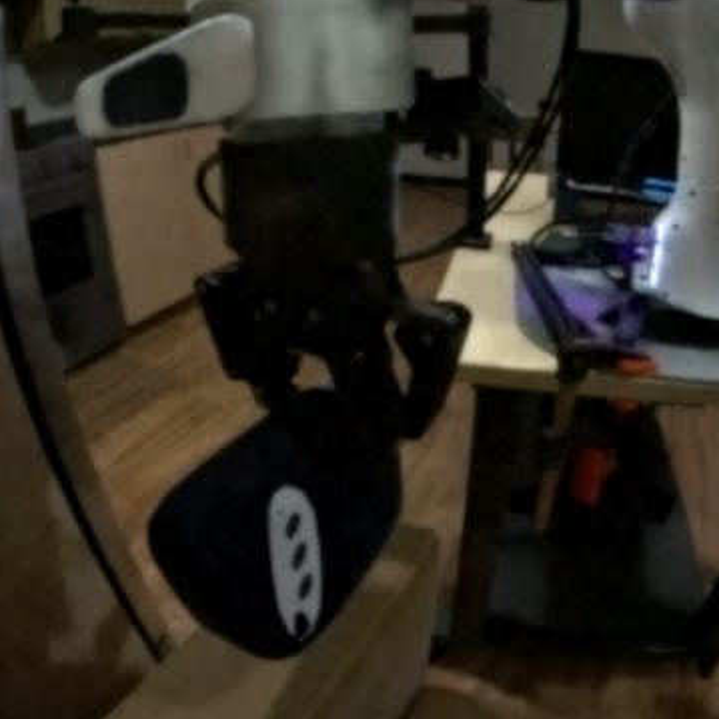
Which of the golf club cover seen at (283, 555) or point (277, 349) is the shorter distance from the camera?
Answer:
golf club cover seen at (283, 555)
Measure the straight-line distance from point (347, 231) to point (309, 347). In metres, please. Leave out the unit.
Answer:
0.068
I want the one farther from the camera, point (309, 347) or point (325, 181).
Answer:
point (309, 347)
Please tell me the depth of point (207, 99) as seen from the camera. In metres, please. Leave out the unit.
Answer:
0.156
